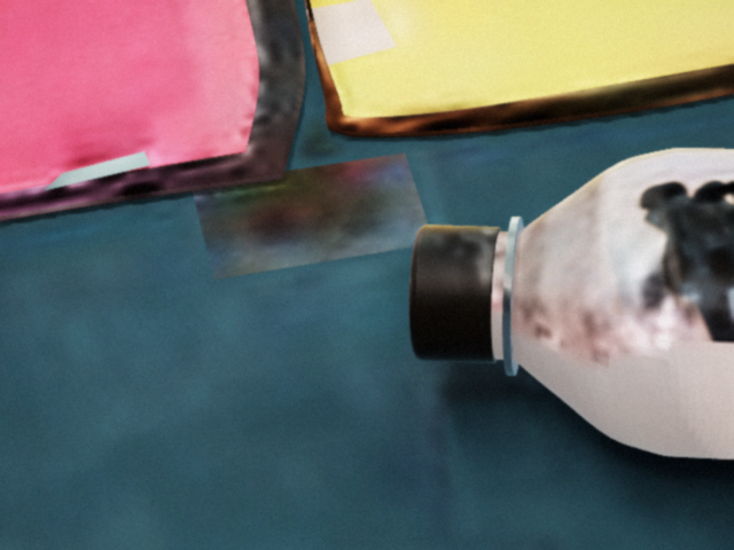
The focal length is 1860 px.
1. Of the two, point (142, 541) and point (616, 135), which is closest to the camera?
point (142, 541)
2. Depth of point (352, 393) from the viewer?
413 millimetres
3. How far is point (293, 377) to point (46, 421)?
56 millimetres
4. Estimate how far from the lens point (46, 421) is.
416 millimetres
